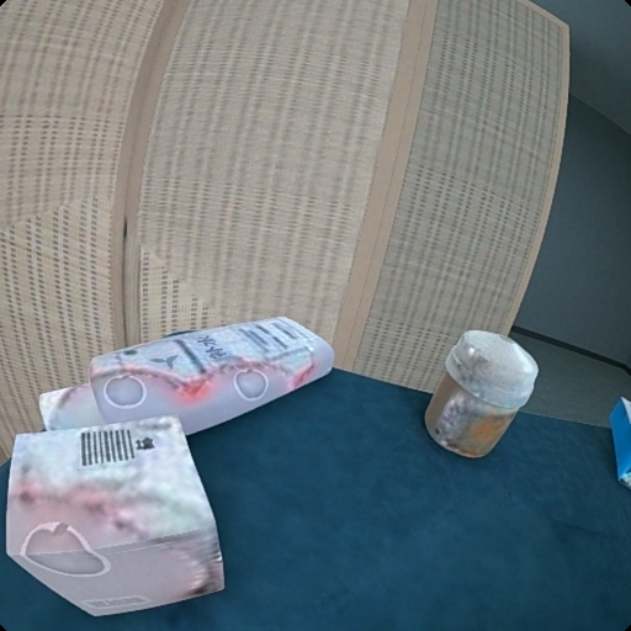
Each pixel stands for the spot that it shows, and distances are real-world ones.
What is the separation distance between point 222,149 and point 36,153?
433mm

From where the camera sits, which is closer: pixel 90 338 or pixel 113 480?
pixel 113 480

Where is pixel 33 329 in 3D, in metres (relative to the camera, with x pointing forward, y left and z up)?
(0.505, 0.670, -0.034)

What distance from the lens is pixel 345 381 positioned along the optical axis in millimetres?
261

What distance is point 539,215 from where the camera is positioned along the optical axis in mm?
638

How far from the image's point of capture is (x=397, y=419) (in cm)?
22.4

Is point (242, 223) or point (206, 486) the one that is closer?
point (206, 486)

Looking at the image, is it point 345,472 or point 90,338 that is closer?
point 345,472

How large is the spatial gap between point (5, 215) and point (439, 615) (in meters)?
0.82

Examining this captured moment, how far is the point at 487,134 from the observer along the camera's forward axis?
57.8 centimetres

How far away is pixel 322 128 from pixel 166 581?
2.422ft

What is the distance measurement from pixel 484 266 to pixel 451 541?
2.411 ft

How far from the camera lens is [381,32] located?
0.49 m

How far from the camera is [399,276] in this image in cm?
73.6

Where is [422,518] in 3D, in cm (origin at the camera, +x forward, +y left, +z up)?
(14.1, -6.1, -11.6)

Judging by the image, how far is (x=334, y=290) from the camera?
0.75 metres

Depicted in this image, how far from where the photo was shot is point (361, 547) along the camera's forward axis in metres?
0.12
